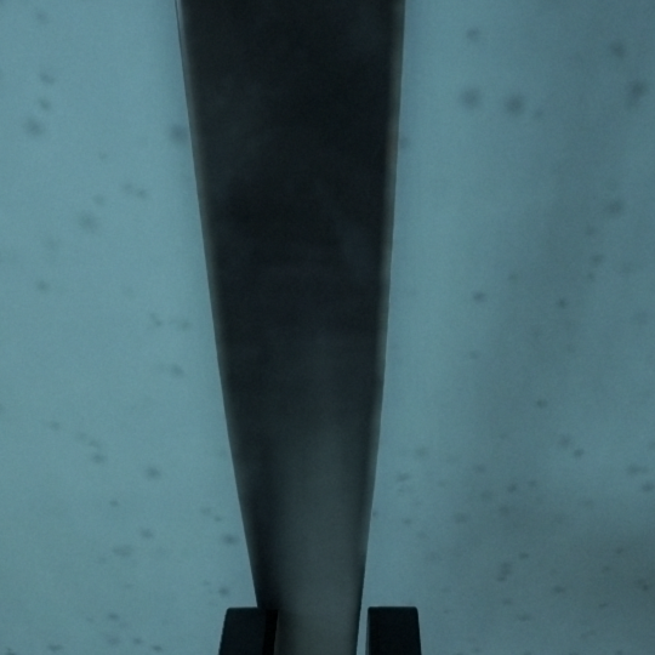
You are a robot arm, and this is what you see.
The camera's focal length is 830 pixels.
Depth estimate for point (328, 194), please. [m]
Roughly 0.074m from the viewpoint.
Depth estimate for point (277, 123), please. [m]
Roughly 0.070m from the viewpoint.
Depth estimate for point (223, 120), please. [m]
Roughly 0.070m from the viewpoint.
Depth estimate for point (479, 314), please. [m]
Roughly 0.114m from the viewpoint.
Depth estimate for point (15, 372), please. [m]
Roughly 0.121m from the viewpoint.
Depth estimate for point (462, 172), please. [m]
Roughly 0.102m from the viewpoint.
